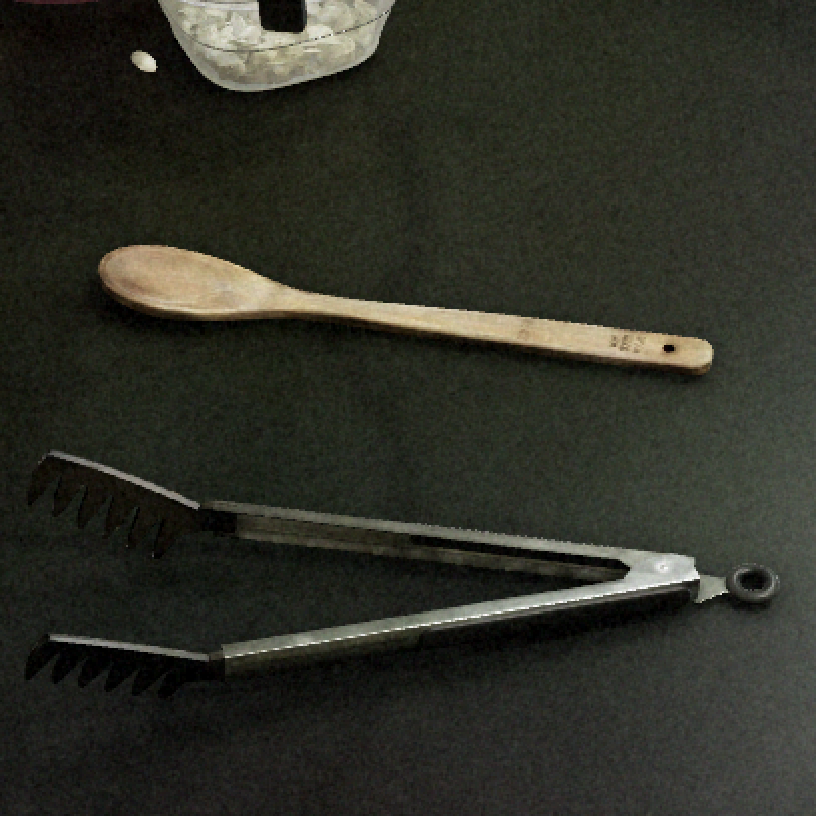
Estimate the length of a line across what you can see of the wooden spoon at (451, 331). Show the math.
True span ~ 29.7 cm
Endpoints: (98, 270), (697, 374)
Span in pixels = sqrt((697 - 98)**2 + (374 - 270)**2) = 608 px
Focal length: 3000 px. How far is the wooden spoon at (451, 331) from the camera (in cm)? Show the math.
Depth = focal length * true span / span in pixels = 3000 * 29.7 / 608 = 146.5 cm
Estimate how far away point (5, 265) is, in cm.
150.6
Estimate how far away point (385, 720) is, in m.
1.255
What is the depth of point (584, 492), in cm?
136.1
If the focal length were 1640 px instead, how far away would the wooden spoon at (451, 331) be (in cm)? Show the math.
Depth = focal length * true span / span in pixels = 1640 * 29.7 / 608 = 80.1 cm
